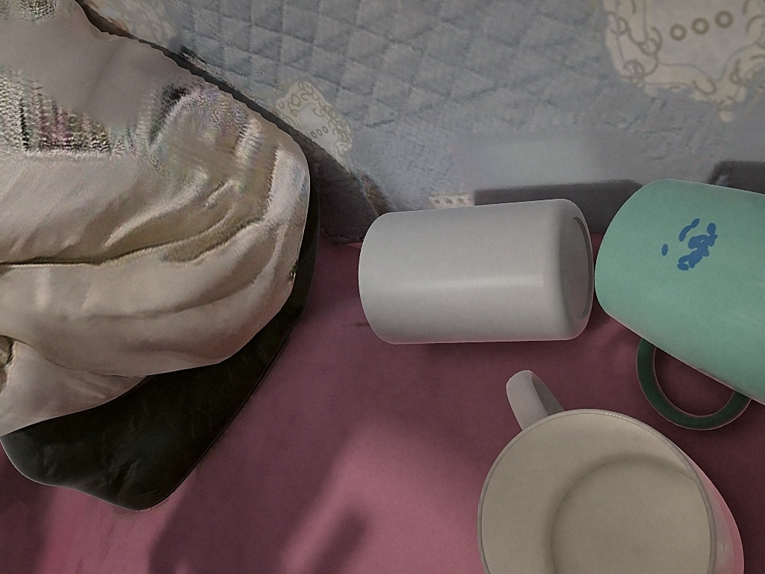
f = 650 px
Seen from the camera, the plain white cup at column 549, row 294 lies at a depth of 310 mm.
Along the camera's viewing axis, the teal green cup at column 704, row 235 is 257 mm out.
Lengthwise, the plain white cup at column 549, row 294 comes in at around 131 mm.
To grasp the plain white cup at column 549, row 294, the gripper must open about 74 mm.
